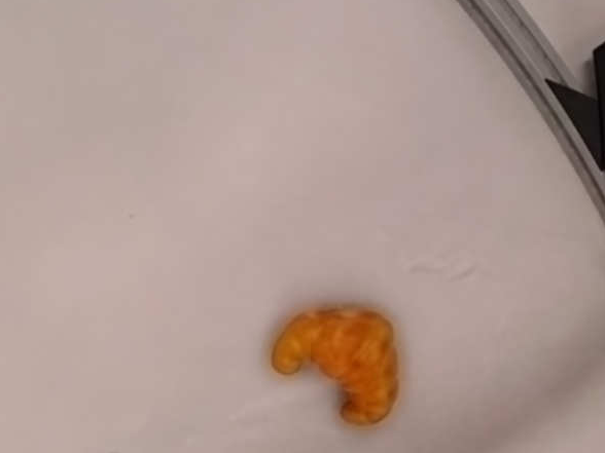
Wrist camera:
Between the point at (90, 251) and the orange brown toy croissant at (357, 354), the distance is 0.130 m.
The estimated distance from the point at (73, 175) to the point at (352, 410) is 0.172 m.
In the real scene, the point at (465, 11) and the point at (221, 50) are separated by 0.136 m, point to point.
Between the point at (73, 175) and the point at (465, 11), the lens is nearest to the point at (73, 175).
